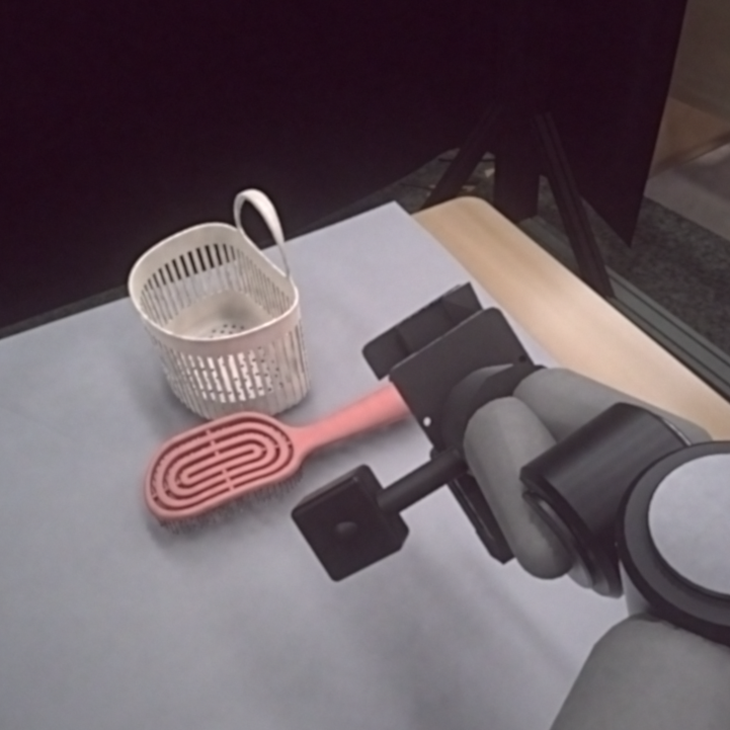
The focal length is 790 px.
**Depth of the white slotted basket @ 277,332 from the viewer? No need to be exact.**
60cm

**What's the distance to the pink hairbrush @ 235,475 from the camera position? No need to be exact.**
57cm

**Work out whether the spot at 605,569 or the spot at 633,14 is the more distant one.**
The spot at 633,14

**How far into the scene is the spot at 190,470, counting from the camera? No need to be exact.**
58cm

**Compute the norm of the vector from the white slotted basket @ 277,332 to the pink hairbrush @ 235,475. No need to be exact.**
11cm

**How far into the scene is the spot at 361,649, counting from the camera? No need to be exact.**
50cm

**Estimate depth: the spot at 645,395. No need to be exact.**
67cm

